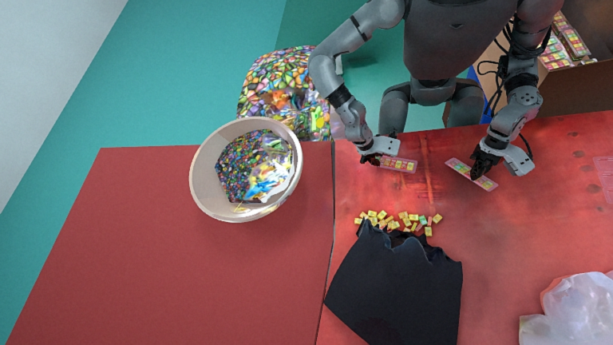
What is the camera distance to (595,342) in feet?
1.759

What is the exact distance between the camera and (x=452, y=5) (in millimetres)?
522

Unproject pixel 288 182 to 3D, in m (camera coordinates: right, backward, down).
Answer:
(-0.062, -0.919, 0.035)

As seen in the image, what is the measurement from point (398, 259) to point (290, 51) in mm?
1252

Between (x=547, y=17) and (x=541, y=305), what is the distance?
2.011 ft

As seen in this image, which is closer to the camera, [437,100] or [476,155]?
[476,155]

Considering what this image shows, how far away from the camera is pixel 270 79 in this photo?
1.360 m

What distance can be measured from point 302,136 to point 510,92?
0.800 meters

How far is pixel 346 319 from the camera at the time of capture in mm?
661

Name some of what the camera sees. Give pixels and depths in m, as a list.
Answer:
- off-white tub [199, 185]: 0.919 m
- black plastic bag [418, 308]: 0.603 m
- multicoloured mosaic-patterned container [290, 71]: 1.335 m
- colourful packet [252, 181]: 0.895 m

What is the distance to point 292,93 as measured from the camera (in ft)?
4.418

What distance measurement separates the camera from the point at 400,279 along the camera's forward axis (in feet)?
1.981

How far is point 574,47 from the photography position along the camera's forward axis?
963 mm

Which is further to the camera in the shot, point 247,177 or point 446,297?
point 247,177

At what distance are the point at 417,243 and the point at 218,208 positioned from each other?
0.613 metres

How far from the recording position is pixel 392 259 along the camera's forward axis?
0.632m

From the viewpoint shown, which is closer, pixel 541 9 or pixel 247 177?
pixel 541 9

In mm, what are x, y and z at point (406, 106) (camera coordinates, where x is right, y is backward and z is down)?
(344, -909, -226)
